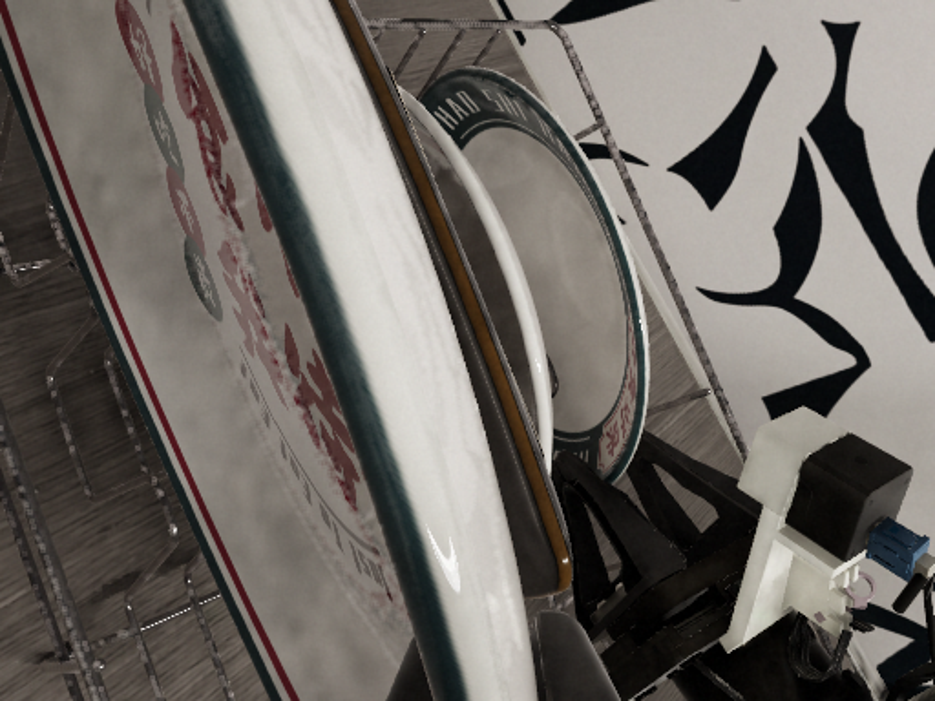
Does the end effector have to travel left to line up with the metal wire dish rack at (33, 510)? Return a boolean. true
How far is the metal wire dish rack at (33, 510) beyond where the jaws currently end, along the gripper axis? 13.0 cm
